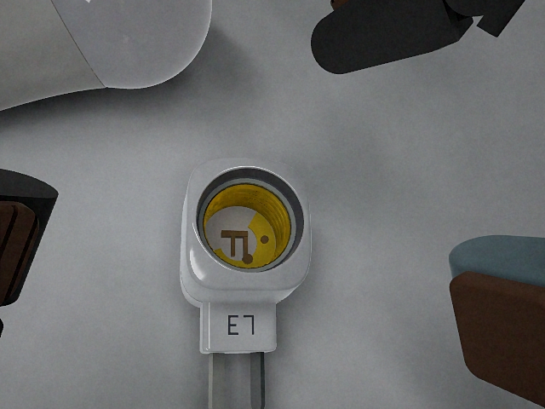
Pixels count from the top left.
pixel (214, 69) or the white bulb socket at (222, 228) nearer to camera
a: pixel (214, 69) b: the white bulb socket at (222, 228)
b: the white bulb socket at (222, 228)
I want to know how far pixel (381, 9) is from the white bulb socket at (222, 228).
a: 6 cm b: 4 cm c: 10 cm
c: 10 cm
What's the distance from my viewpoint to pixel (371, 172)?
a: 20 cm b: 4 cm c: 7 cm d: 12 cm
a: 20 cm
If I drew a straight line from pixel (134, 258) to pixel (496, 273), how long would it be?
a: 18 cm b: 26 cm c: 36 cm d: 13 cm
d: 13 cm
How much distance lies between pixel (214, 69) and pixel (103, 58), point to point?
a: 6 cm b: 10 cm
a: 6 cm
